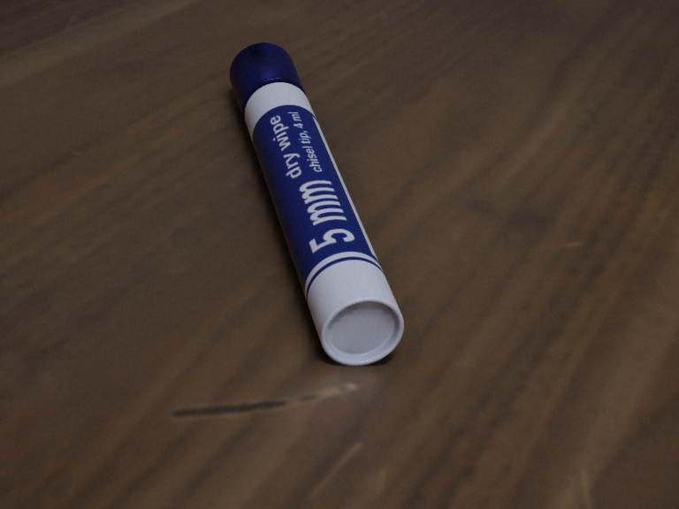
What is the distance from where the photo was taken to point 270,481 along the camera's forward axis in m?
0.223

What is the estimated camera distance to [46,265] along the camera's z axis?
264 mm

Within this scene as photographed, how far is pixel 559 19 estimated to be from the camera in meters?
0.452

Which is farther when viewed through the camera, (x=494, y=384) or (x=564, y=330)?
(x=564, y=330)

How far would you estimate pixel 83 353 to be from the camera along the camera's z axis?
9.52 inches

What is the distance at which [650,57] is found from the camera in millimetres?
437

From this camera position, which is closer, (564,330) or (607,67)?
(564,330)

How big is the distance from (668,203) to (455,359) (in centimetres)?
10.9

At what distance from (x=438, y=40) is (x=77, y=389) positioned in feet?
0.714

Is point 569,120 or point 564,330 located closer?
point 564,330

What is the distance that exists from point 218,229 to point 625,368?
0.310 feet

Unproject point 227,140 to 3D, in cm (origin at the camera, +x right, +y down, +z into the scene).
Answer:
(-2.8, -2.9, 32.6)

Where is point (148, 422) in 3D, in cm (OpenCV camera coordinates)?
(-3.4, 3.0, 22.9)

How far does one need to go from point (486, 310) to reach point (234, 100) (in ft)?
0.339

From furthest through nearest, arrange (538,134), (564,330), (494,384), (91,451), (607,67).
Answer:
1. (607,67)
2. (538,134)
3. (564,330)
4. (494,384)
5. (91,451)

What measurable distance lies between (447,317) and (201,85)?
0.112 m

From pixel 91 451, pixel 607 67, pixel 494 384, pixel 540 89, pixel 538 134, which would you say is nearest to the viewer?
pixel 91 451

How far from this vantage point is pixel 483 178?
33.6cm

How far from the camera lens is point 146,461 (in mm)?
220

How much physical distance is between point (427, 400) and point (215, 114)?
11.9 centimetres

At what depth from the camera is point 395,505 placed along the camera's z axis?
224 mm

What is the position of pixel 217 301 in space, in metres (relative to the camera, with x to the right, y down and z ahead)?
(-0.025, 0.010, 0.265)

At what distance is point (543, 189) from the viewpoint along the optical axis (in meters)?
0.338
